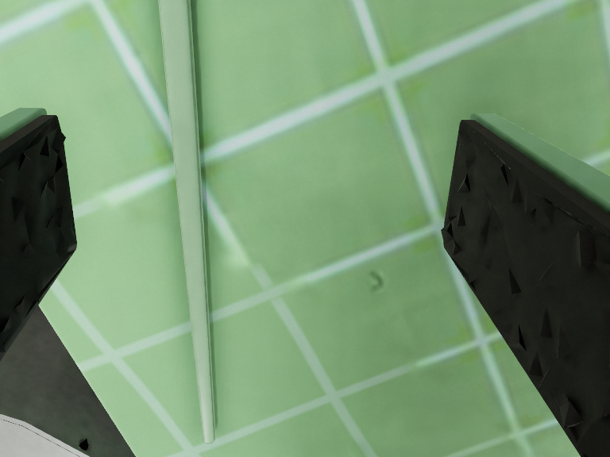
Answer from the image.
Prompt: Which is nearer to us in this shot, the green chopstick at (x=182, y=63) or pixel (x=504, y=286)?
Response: Pixel (x=504, y=286).

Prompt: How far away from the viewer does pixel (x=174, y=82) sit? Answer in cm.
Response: 12 centimeters.

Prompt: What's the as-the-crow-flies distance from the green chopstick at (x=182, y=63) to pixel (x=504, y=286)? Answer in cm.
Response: 8 centimeters.

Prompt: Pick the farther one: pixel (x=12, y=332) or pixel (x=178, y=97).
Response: Pixel (x=178, y=97).

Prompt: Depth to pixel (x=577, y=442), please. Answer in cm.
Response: 6 centimeters.

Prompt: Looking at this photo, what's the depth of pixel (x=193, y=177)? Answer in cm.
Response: 13 centimeters.

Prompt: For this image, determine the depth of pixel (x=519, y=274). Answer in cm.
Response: 7 centimeters.

